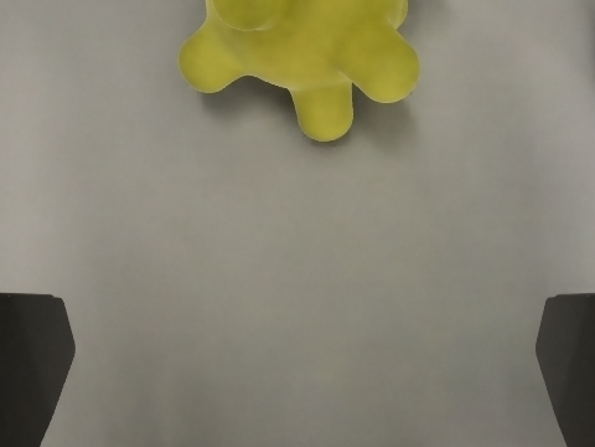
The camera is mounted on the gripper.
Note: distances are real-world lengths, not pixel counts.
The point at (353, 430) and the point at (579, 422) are 9.1 cm apart.
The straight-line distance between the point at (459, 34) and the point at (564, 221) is 6.2 cm.
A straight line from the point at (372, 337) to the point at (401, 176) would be 4.4 cm long.
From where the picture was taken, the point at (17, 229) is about 21.0 cm away.
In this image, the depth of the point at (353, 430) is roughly 18.6 cm.
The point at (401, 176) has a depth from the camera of 20.6 cm.
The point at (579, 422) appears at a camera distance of 10.2 cm.
